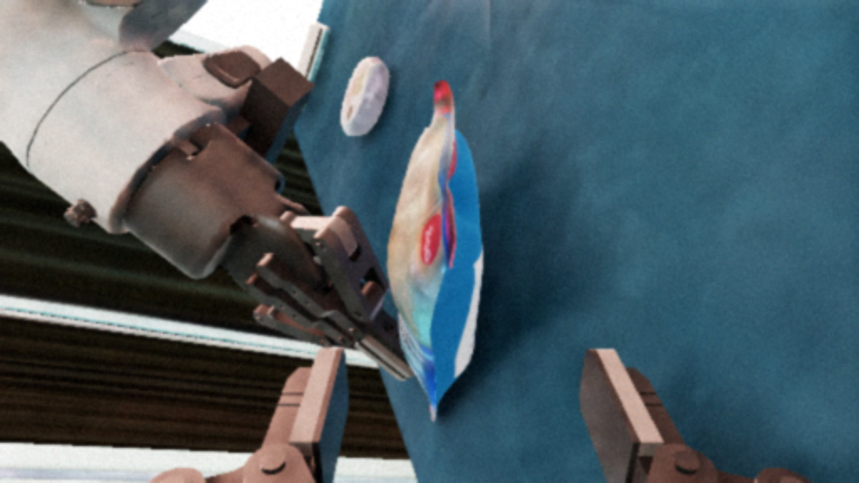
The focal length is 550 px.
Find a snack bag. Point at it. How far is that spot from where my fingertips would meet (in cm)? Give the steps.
Where the fingertips would meet: at (464, 374), depth ≈ 15.7 cm
Snack bag: at (433, 336), depth ≈ 23.2 cm
Ahead = object depth − fingertip depth = 23.2 − 15.7 = 7.5 cm
Right of the fingertips ≈ -0.8 cm
Down from the fingertips ≈ 0.2 cm
Total distance = √(ahead² + right² + down²) = √(7.5² + (-0.8)² + 0.2²) = 7.5 cm
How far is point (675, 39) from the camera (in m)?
0.221
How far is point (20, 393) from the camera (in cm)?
59.8
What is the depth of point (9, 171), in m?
0.919
